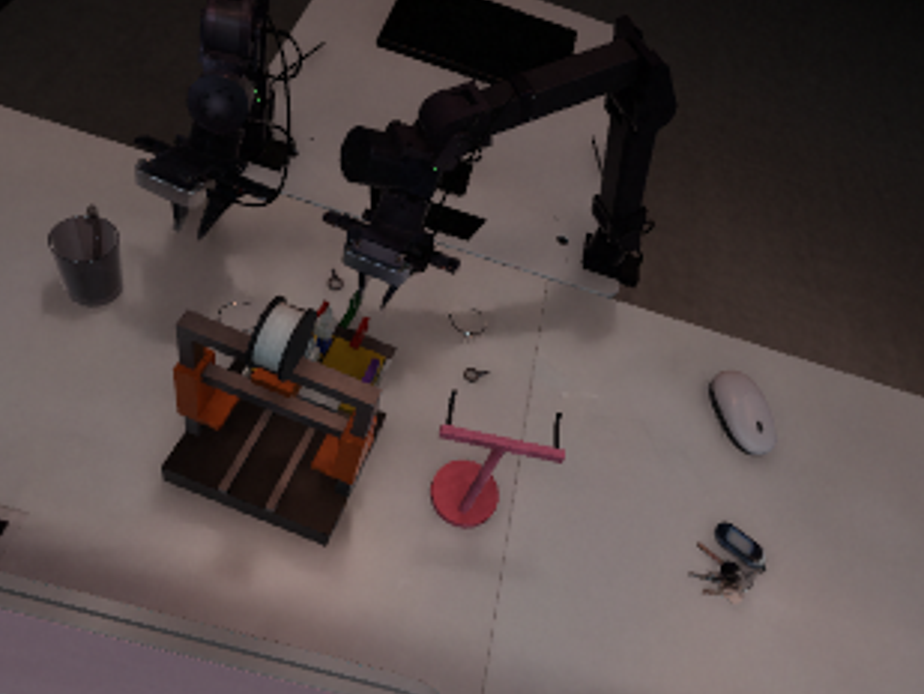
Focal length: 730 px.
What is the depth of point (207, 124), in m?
0.774
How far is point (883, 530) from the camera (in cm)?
103.8
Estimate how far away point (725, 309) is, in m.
2.360
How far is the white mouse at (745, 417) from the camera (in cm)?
102.8
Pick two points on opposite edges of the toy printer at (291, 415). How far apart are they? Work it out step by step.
Actual span ≈ 21.1 cm
Edges: (176, 396), (379, 430)
Apparent span = sqrt((379 - 176)^2 + (430 - 396)^2) = 206 px
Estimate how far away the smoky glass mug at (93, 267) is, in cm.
88.4
